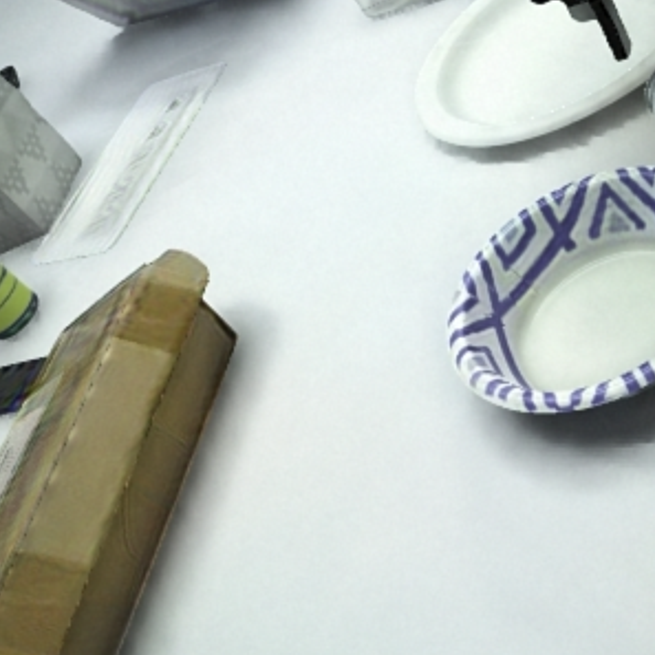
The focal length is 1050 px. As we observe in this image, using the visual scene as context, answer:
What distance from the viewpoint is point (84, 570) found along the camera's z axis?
53.9cm

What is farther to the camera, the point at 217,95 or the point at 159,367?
the point at 217,95

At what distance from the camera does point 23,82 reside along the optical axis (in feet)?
4.430

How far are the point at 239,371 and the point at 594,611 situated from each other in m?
0.311

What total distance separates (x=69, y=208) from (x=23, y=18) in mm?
686

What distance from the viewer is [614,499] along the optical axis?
17.98 inches

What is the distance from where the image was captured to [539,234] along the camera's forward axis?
554mm

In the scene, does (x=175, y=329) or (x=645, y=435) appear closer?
(x=645, y=435)

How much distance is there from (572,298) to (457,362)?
81 mm

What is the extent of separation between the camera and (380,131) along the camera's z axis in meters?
0.771

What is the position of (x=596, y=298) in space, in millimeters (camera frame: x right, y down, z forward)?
(138, -15, 537)

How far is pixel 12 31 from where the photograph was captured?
1.545 m

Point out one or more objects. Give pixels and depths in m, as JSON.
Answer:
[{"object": "long cardboard box", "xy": [40, 609], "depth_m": 0.526}]

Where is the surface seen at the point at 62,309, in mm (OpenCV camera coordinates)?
(-216, -15, 874)

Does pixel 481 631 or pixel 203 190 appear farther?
pixel 203 190

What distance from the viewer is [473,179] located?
0.667m

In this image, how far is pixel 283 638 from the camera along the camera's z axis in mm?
515

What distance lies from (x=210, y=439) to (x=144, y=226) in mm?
297
